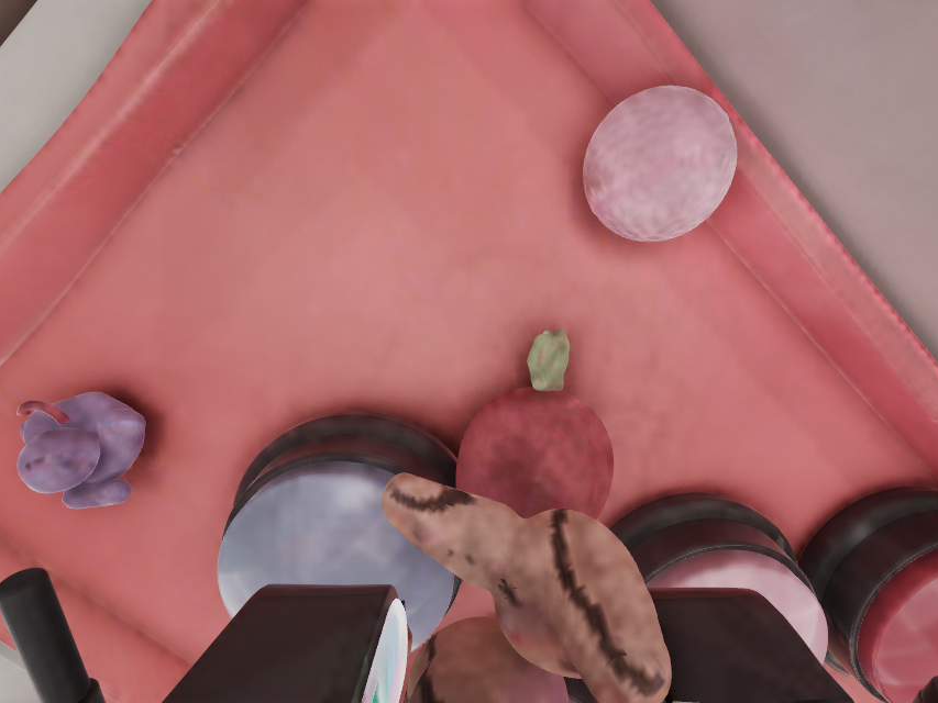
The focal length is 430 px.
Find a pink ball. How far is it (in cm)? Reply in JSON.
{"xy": [668, 154], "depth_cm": 10.8}
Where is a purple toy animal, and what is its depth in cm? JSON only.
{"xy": [85, 465], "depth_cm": 12.8}
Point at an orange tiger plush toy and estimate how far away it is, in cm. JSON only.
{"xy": [592, 625], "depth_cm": 6.2}
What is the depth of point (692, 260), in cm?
15.4
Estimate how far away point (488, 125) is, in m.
0.141
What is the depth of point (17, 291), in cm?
13.7
